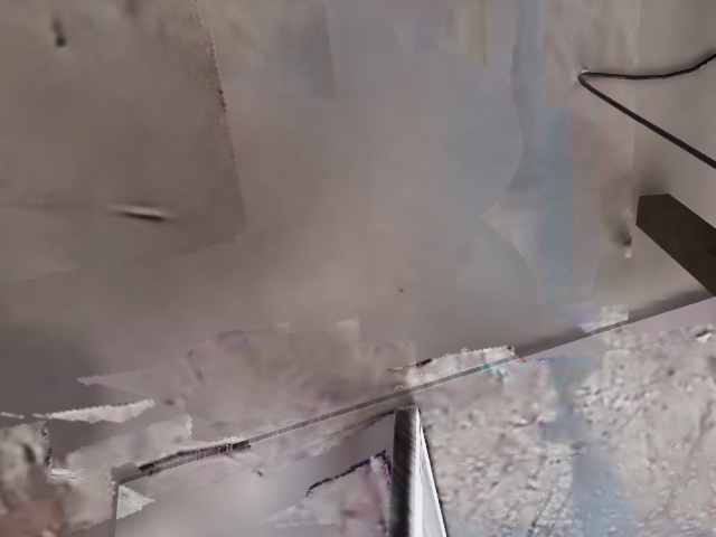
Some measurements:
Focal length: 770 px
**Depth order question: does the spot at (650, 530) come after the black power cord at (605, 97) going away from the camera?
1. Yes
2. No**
1.

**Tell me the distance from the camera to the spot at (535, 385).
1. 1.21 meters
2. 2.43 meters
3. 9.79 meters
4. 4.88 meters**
1.

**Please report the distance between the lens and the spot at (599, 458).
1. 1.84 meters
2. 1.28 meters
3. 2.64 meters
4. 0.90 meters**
2.

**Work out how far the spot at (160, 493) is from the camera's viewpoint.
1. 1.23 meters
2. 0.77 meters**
1.

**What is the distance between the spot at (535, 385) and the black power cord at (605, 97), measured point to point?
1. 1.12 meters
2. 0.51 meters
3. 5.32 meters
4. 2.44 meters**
2.

